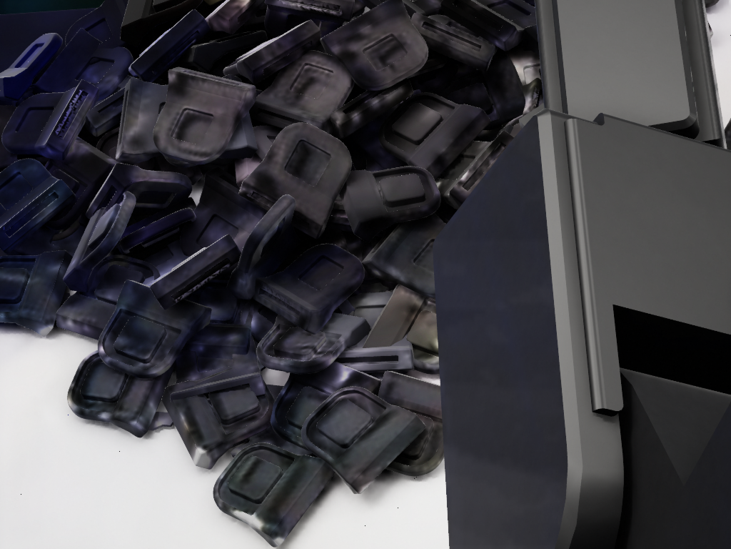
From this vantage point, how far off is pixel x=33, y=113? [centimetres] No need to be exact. I'd say 116 cm.
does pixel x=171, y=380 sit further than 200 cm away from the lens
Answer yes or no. No
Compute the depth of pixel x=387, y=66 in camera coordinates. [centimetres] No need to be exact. Approximately 111 cm.
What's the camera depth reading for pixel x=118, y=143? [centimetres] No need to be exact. It's roughly 113 cm from the lens.
